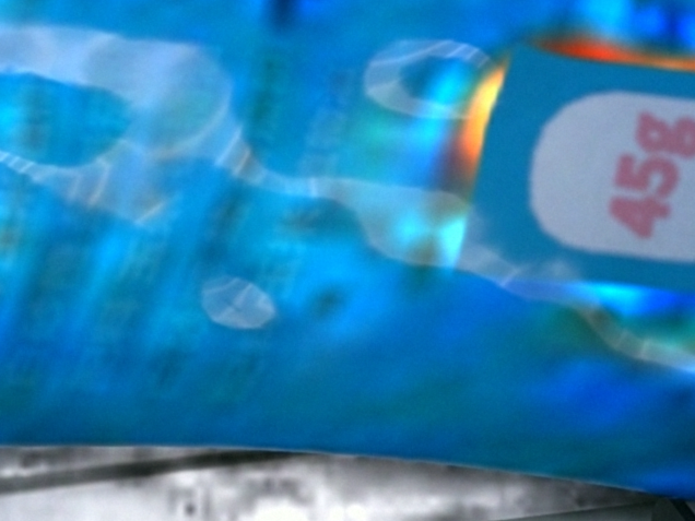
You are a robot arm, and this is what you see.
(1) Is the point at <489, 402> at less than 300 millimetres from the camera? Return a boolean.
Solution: true
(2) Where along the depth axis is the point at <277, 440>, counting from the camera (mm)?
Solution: Its depth is about 121 millimetres.
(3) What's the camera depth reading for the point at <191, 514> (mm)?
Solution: Somewhere near 163 millimetres.
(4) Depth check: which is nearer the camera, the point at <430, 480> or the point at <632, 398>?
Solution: The point at <632, 398> is the nearer one.
